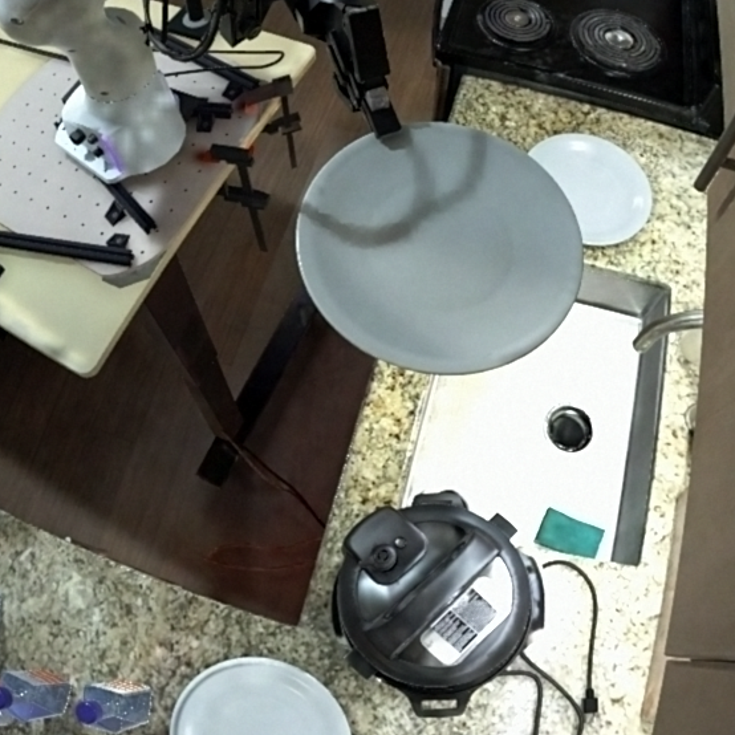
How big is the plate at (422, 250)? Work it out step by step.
Actual size ≈ 22.4 cm
Edges: (296, 248), (583, 248)
Size in the image = 583 - 296 = 287 px
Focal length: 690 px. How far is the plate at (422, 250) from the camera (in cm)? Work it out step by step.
Distance = focal length · actual size / size in the image = 690 · 22.4 / 287 = 53.9 cm
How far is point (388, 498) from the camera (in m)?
1.01
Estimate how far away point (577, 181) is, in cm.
132.8
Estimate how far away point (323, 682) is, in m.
0.86
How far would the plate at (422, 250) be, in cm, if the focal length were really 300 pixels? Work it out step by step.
Distance = focal length · actual size / size in the image = 300 · 22.4 / 287 = 23.4 cm
